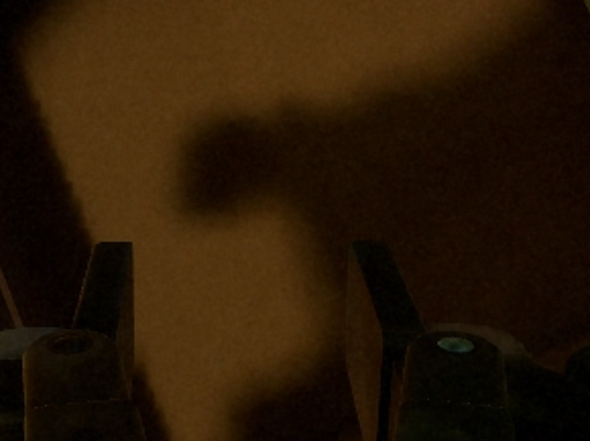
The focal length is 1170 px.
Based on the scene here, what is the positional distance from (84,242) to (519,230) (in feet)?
0.571

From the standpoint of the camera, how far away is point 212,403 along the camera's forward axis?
446 millimetres

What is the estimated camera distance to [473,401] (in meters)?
0.130

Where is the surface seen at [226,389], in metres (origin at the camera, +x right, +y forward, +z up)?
(-0.026, 0.447, -0.065)

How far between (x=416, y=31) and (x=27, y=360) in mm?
362

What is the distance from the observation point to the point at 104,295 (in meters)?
0.160

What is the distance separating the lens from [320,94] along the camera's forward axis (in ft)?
1.530

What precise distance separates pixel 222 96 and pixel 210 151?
0.023 m

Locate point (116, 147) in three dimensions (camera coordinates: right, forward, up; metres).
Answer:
(-0.069, 0.448, 0.028)

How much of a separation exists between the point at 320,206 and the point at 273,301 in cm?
4.2

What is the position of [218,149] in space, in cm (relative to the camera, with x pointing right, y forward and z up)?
(-3.0, 45.6, 2.8)

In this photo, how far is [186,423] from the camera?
443 mm

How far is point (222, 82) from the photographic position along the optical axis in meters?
0.459

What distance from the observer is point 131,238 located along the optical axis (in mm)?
446

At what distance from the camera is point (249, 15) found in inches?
18.26

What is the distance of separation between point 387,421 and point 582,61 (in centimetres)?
36.4

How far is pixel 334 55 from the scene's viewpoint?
469mm
